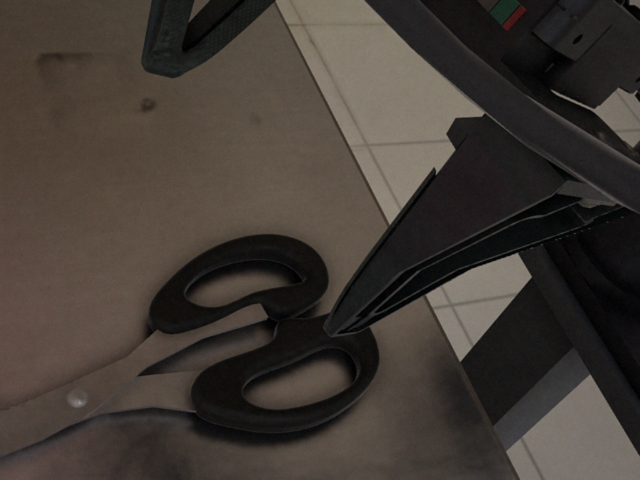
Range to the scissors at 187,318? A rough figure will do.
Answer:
32 centimeters
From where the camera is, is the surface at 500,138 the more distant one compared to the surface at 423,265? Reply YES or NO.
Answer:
NO
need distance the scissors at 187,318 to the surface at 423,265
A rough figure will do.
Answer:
15 centimeters
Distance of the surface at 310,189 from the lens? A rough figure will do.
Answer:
39 centimeters
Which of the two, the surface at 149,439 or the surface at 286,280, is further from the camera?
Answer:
The surface at 286,280
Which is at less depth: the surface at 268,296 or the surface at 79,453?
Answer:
The surface at 79,453
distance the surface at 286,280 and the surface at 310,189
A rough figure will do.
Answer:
6 centimeters
